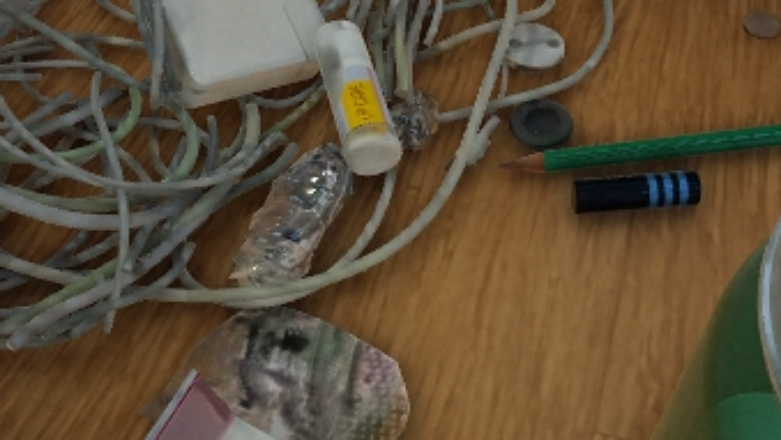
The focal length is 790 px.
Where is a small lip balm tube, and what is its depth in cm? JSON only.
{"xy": [346, 70], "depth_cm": 32.7}
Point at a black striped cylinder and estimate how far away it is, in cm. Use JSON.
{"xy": [607, 196], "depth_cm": 31.1}
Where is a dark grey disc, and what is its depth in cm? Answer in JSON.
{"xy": [547, 125], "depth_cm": 34.7}
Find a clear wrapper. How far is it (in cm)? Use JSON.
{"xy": [275, 224], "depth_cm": 29.6}
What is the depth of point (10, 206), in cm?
25.0
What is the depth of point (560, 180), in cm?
33.3
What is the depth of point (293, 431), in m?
0.266
